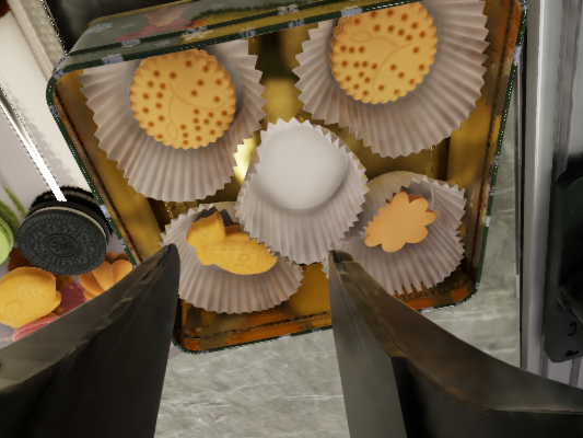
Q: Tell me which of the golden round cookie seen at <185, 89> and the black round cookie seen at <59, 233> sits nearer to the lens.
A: golden round cookie
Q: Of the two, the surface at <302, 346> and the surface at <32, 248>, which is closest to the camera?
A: surface at <32, 248>
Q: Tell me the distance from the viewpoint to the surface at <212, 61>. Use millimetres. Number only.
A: 195
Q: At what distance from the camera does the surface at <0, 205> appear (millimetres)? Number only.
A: 240
